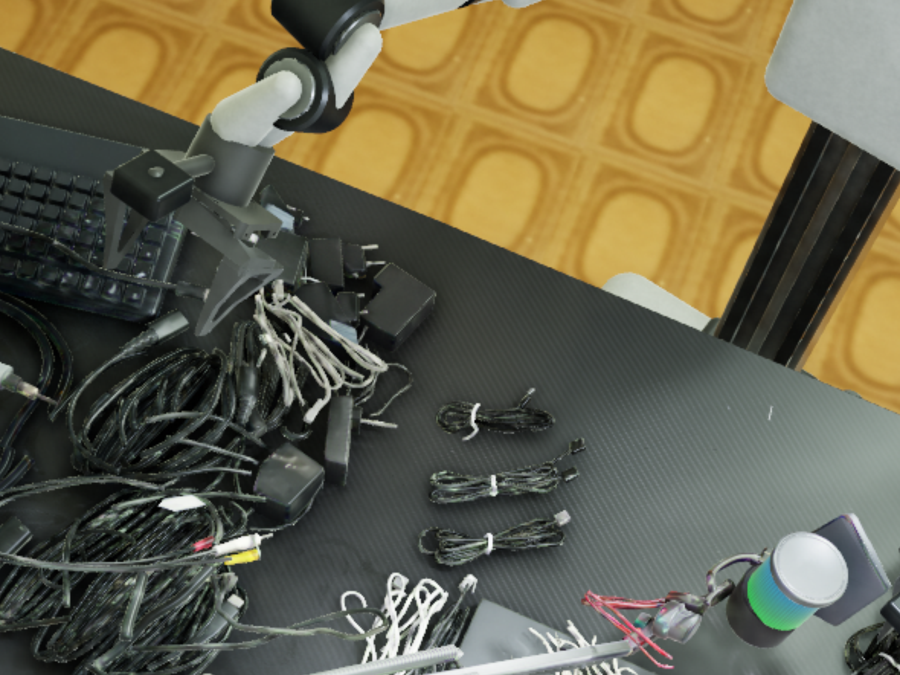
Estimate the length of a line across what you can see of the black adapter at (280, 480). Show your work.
Physical size ~ 5.4 cm
Endpoints: (262, 462), (306, 506)
Apparent size = sqrt((306 - 262)**2 + (506 - 462)**2) = 62 px
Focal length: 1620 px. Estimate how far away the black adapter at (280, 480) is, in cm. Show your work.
Depth = focal length * physical size / apparent size = 1620 * 5.4 / 62 = 141.1 cm
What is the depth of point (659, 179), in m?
2.483
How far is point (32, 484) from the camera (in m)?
1.296
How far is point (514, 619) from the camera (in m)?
1.312
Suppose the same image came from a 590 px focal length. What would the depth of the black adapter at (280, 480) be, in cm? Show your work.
Depth = focal length * physical size / apparent size = 590 * 5.4 / 62 = 51.4 cm
